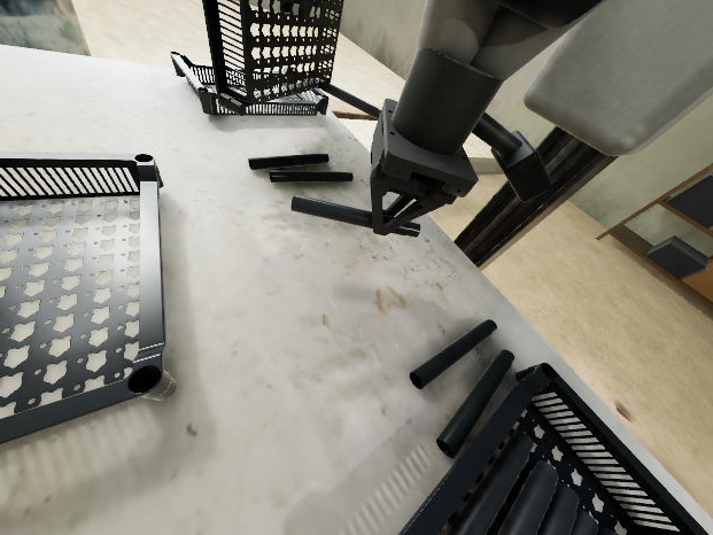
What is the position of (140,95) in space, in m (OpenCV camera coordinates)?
(-0.371, -0.296, 0.393)

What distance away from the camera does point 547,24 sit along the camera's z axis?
0.347 ft

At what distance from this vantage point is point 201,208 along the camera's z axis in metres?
0.29

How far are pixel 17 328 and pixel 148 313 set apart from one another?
0.10m

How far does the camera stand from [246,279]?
24.6cm

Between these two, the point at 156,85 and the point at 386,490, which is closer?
the point at 386,490

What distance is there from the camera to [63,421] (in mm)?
121

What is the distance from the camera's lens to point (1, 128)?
10.81 inches

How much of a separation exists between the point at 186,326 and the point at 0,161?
22.3 centimetres

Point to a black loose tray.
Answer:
(533, 382)

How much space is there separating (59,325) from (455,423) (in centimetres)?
33.5

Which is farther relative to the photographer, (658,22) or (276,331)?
(658,22)

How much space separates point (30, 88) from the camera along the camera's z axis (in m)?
0.33

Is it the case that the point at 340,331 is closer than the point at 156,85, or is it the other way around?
the point at 340,331

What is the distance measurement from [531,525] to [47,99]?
0.73 meters

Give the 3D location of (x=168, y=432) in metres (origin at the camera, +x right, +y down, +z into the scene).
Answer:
(-0.133, 0.116, 0.161)

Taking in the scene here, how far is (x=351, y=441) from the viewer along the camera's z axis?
187 millimetres

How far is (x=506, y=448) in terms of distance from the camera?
20.4cm

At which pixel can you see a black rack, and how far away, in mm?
(149,377), 153 mm
